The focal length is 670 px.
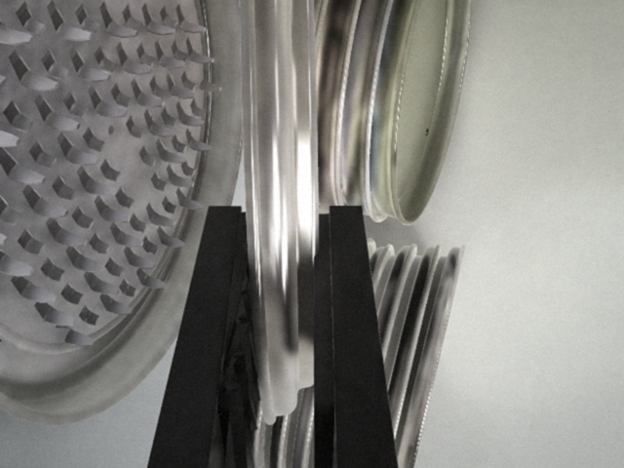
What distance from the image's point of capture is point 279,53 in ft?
0.355

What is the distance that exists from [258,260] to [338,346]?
2.0 centimetres

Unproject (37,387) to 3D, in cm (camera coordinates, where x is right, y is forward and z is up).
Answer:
(-7.1, 17.3, -4.0)

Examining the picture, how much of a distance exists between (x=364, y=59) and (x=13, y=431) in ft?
0.599

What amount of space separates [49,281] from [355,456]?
0.102 meters

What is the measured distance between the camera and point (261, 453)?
380 millimetres

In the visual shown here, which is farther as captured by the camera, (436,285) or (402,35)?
(436,285)

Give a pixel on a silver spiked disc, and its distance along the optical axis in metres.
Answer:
[134,196], 0.196 metres

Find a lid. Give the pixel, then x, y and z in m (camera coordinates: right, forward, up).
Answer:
(401, 331), at (0.040, 0.304, -0.044)

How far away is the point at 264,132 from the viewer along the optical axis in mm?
108

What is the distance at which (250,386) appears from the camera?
11.9cm

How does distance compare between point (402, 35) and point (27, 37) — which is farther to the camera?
point (402, 35)

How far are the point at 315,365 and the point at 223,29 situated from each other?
15.4 cm

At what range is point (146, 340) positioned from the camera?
21.5 centimetres

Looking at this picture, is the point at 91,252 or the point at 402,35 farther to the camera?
the point at 402,35

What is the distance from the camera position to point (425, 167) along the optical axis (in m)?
0.399

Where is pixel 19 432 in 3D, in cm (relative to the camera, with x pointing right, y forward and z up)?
(-7.5, 17.2, -5.1)

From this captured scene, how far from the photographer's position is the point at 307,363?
14.3 cm

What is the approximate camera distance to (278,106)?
0.356 feet
